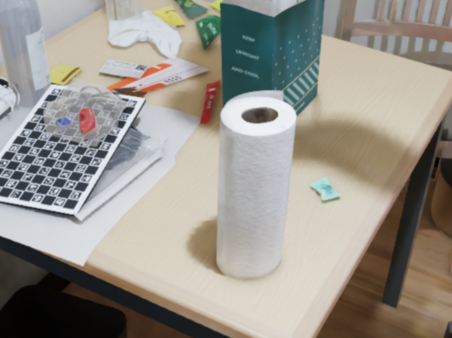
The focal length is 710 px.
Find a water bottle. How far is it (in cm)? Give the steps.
Position in the image: (30, 71)
Edge pixels: (1, 51), (44, 43)
Size in the image = √((44 − 1)² + (51 − 43)²) = 44 px
True size ≈ 7.9 cm
Distance = focal length × true size / size in the image = 710 × 7.9 / 44 = 127.5 cm
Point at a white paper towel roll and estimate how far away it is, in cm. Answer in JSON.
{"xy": [251, 188], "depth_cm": 98.4}
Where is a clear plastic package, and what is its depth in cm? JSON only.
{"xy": [132, 152], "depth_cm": 128.5}
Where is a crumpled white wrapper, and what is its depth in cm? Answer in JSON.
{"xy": [165, 42], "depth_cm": 165.9}
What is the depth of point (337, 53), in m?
1.704
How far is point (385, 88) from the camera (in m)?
1.588
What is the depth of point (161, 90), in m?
1.517
